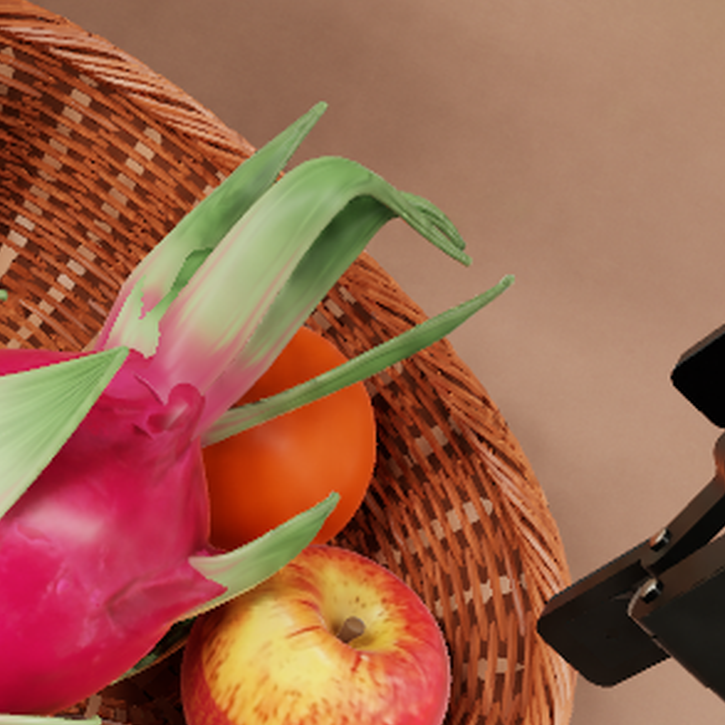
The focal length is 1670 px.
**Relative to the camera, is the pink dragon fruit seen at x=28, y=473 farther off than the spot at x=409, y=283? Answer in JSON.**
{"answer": false}

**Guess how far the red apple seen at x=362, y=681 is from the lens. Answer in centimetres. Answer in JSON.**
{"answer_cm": 43.7}

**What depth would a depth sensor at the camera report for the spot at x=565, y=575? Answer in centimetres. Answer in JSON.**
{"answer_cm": 49.0}

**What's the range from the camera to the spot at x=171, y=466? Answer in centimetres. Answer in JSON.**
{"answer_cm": 42.3}

